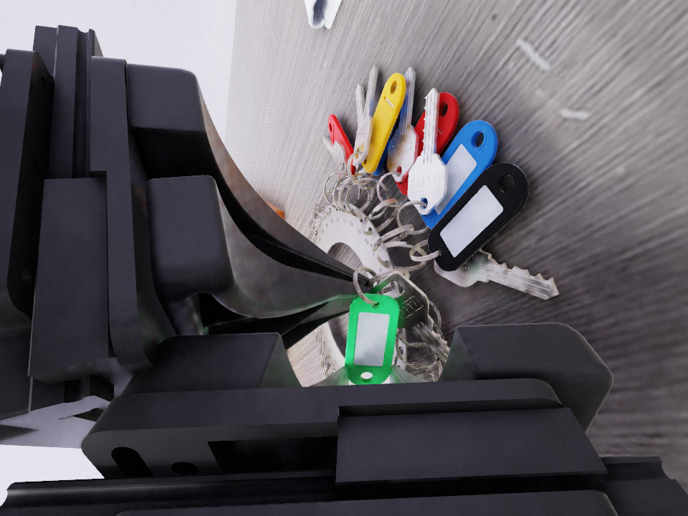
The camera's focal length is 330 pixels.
| the black plastic key tag at pixel x=491, y=211 maximum length | 4.9 cm |
